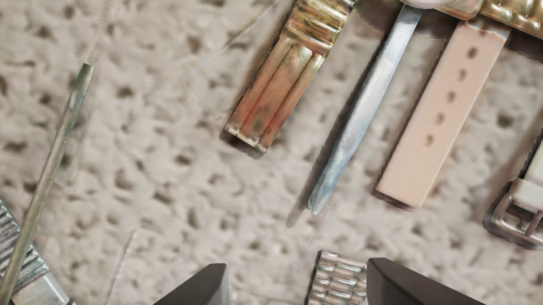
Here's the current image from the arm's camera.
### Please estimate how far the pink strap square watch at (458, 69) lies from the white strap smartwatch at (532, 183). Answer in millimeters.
45 mm.

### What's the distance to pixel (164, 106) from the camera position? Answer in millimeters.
155 mm.

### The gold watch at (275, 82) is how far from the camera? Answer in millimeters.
148 mm.

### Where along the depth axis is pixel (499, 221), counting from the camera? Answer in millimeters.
154 mm.

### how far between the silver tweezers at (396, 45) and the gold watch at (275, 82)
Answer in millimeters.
41 mm.

